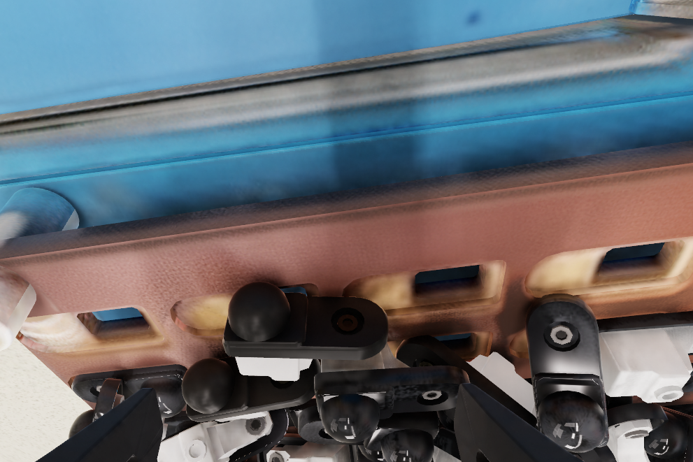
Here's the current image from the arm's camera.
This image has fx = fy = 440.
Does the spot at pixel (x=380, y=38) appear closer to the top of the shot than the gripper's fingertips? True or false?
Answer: True
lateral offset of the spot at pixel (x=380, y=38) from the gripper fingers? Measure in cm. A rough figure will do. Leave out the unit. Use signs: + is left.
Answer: -2
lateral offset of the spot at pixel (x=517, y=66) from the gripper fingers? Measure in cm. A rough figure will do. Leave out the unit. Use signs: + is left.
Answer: -7
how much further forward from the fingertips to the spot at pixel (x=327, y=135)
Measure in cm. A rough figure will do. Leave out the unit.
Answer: 8
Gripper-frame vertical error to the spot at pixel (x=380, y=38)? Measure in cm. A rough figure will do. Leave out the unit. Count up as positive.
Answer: 8
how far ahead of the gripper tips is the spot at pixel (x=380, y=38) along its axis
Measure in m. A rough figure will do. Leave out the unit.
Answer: 0.07
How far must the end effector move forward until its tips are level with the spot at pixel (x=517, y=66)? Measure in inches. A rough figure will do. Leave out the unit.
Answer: 3
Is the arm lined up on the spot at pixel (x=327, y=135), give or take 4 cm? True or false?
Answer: False
